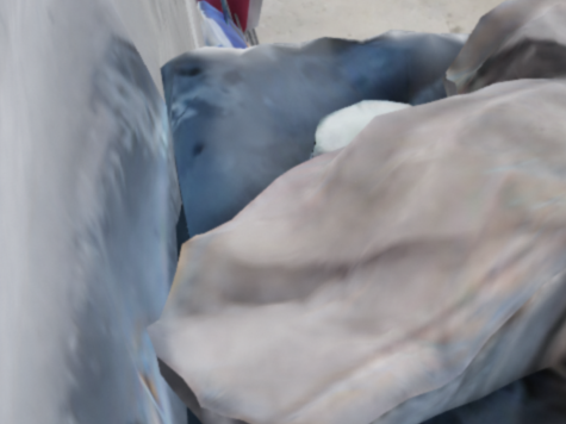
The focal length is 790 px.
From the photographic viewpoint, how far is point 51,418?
116 millimetres

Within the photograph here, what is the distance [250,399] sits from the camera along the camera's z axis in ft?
0.418

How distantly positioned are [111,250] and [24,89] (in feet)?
0.168

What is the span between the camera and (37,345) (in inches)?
4.61

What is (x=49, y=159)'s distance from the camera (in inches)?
5.66

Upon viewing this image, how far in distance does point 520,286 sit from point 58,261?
3.03 inches

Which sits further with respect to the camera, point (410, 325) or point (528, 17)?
point (528, 17)

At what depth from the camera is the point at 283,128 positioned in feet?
0.645

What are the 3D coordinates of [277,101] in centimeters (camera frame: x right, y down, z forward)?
(-0.1, -2.8, 19.8)

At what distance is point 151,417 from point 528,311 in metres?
0.080

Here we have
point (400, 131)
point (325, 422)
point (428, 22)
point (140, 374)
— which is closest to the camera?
point (325, 422)

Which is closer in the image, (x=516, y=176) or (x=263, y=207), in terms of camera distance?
(x=516, y=176)

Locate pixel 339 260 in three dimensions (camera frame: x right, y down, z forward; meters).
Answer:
(0.010, 0.009, 0.140)

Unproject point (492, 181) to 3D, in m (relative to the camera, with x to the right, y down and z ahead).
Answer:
(0.034, -0.005, 0.128)

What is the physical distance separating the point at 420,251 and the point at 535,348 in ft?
0.094

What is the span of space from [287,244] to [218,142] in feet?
0.156

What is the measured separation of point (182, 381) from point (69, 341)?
0.020 meters

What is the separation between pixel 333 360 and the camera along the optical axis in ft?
0.424

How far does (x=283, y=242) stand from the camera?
147 mm

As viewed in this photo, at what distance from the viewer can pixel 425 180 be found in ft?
0.430

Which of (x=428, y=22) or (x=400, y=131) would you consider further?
(x=428, y=22)

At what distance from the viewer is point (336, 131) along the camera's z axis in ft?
0.585

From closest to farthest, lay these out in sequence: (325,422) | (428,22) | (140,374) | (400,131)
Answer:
1. (325,422)
2. (400,131)
3. (140,374)
4. (428,22)
